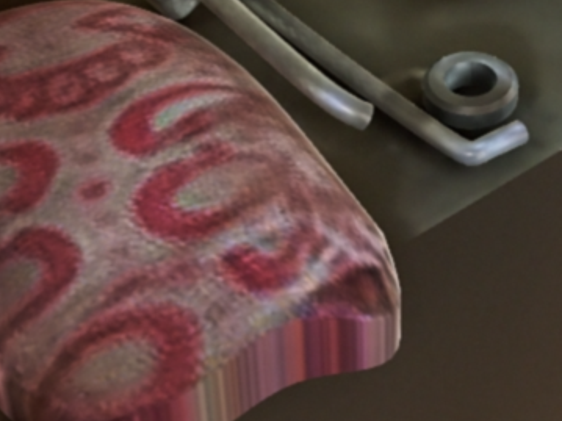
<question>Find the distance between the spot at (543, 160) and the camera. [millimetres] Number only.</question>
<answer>637</answer>
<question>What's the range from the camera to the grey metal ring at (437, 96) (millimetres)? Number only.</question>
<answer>643</answer>
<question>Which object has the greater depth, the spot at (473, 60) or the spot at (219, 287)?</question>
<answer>spot at (473, 60)</answer>
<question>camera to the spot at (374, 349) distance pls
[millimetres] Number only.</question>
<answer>570</answer>
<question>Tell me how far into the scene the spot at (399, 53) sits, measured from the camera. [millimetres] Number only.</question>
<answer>679</answer>
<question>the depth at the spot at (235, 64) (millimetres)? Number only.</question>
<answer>632</answer>
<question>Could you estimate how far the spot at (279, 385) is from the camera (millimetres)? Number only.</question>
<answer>569</answer>
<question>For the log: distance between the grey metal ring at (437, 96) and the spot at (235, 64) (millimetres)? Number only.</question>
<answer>69</answer>
